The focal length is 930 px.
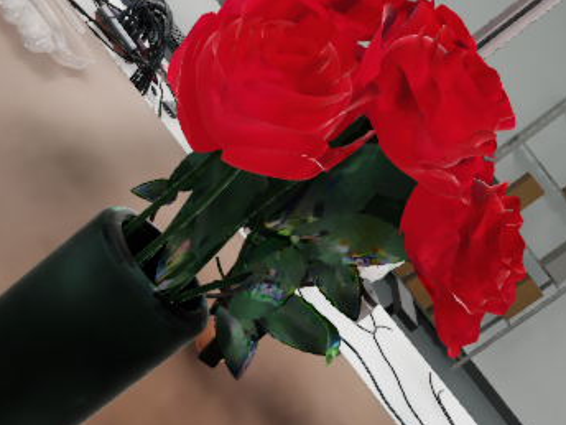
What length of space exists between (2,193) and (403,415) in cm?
94.5

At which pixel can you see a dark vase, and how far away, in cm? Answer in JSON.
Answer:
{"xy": [74, 313], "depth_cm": 51.8}

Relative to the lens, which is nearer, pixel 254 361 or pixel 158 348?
pixel 158 348

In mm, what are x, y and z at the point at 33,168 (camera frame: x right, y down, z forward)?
(-265, -46, 981)

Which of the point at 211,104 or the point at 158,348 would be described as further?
the point at 158,348

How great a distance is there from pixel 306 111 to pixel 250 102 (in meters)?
0.03

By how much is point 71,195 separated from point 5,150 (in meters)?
0.10

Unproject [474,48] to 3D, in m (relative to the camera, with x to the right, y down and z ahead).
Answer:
(0.101, -0.087, 0.495)

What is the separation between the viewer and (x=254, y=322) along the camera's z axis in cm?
54.8

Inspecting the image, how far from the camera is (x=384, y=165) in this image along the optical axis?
0.50 m

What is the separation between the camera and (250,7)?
0.42 meters

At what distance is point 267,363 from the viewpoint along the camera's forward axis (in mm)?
1196

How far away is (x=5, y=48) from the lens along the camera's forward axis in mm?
1145

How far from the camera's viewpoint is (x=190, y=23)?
7.819 ft

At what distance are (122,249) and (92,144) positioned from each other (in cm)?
69.0

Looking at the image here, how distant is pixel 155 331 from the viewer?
52.2cm

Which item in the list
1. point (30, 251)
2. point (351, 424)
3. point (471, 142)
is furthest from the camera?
point (351, 424)

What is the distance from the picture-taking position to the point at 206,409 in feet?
3.12
